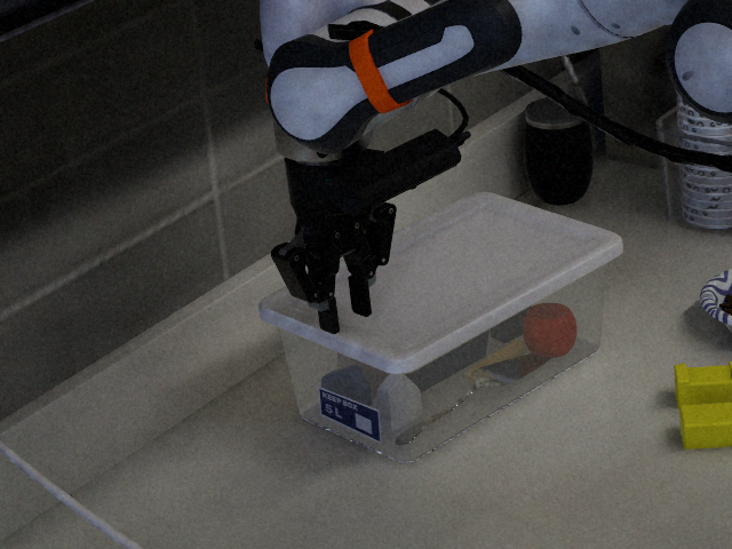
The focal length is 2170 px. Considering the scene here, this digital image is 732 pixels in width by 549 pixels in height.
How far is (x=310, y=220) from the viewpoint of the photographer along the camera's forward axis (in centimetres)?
196.0

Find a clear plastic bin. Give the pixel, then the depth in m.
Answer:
(364, 412), 2.064 m

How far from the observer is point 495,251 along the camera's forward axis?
7.163 feet

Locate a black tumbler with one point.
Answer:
(547, 159)

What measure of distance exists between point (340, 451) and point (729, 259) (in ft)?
1.805

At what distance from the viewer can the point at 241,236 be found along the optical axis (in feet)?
7.306

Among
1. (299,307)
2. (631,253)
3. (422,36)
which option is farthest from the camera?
(631,253)

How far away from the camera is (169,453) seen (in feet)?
6.964

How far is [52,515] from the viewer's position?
2040 millimetres

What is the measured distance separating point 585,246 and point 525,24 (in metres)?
0.531

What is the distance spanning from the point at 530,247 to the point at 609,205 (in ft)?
1.262

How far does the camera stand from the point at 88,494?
2.067 m

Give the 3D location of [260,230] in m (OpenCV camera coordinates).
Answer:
(-0.110, -0.046, 2.249)

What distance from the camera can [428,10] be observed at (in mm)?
1697

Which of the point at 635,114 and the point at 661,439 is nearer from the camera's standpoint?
the point at 661,439

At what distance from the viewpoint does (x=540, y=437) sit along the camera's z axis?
82.12 inches

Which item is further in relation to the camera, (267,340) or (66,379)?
(267,340)

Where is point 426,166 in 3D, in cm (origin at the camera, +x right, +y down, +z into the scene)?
(5.3, -9.6, 191.6)

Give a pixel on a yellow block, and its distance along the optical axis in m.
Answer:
(715, 422), 2.030 m

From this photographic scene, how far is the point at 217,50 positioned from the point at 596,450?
53.8 centimetres
